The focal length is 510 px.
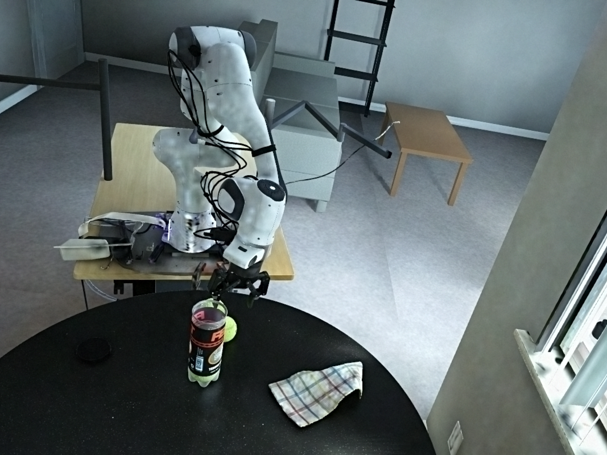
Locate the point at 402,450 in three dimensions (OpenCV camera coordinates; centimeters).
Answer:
(22.6, 50.7, 116.6)

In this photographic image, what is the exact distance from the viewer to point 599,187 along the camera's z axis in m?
1.169

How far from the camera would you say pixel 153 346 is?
131.7 cm

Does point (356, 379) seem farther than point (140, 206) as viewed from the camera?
No

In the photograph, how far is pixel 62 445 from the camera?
3.472 ft

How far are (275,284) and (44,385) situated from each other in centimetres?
171.0

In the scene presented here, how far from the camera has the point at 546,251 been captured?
135.4 cm

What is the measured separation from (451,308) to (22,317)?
216.9 centimetres

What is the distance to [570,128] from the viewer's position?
133.1 centimetres

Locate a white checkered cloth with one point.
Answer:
(311, 396)

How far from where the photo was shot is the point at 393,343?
2.572 m

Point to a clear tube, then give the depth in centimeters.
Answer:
(205, 367), 118.6 centimeters

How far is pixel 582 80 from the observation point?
130.6 cm

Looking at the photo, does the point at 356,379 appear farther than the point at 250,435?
Yes

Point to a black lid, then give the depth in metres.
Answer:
[85, 352], 1.257 metres

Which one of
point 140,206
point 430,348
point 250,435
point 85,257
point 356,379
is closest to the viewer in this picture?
point 250,435

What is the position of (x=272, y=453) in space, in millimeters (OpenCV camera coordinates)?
(-67, 487, 1111)

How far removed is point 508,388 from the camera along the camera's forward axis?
145.1 centimetres

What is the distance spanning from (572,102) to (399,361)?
1.517 meters

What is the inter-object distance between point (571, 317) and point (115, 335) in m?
1.165
